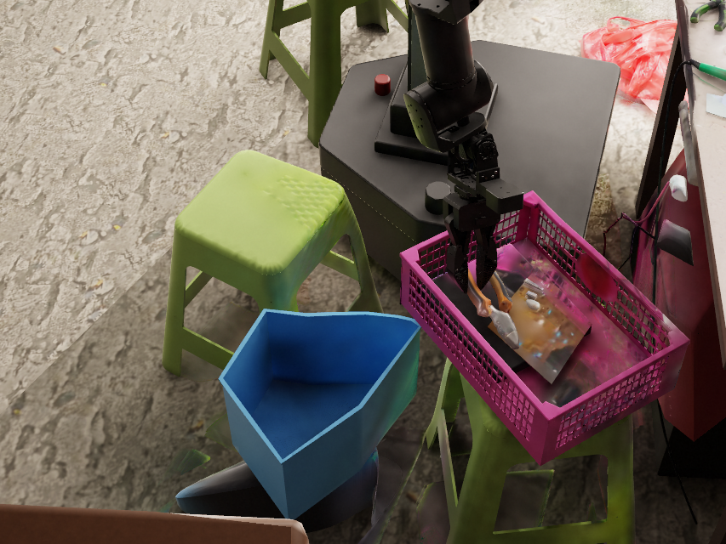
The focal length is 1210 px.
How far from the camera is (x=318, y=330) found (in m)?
2.192

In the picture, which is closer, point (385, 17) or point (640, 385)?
point (640, 385)

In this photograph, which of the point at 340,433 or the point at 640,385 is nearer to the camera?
the point at 640,385

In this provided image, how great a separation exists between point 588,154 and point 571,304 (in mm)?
600

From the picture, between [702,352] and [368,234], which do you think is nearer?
[702,352]

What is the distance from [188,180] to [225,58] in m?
0.446

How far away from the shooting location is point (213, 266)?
2.294 m

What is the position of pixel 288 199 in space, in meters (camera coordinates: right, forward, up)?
(-0.142, 2.314, 0.139)

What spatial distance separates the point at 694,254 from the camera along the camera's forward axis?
2.127m

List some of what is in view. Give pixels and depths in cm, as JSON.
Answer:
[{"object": "pale note paper", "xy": [718, 106], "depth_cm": 193.6}, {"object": "green plastic stool", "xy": [271, 230], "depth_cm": 227.0}, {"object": "pink plastic basket", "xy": [585, 388], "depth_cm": 198.1}, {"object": "blue plastic container", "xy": [348, 392], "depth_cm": 232.1}]

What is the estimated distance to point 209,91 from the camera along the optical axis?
3151 millimetres

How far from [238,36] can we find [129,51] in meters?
0.294

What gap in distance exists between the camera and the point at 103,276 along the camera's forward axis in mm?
2776

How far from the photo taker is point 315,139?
3002mm

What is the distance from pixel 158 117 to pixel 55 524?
271.3cm

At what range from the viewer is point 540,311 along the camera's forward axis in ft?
6.752

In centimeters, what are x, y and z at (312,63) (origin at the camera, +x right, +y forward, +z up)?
(-11.9, 287.5, 49.7)

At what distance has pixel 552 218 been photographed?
208.5 centimetres
